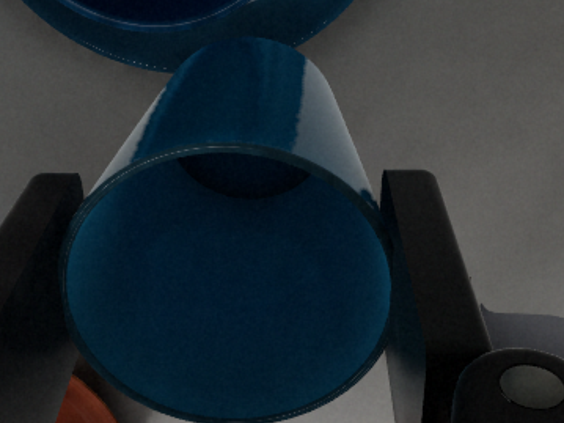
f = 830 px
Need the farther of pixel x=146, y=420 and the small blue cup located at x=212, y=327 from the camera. pixel x=146, y=420
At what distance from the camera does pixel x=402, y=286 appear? 8.8 cm
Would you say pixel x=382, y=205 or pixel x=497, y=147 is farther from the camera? pixel x=497, y=147
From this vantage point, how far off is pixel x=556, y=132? 21.2 cm
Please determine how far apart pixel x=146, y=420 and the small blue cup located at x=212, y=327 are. 15.3 cm
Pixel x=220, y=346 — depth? 12.0 cm
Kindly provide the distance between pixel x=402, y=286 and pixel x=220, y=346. 4.0 cm
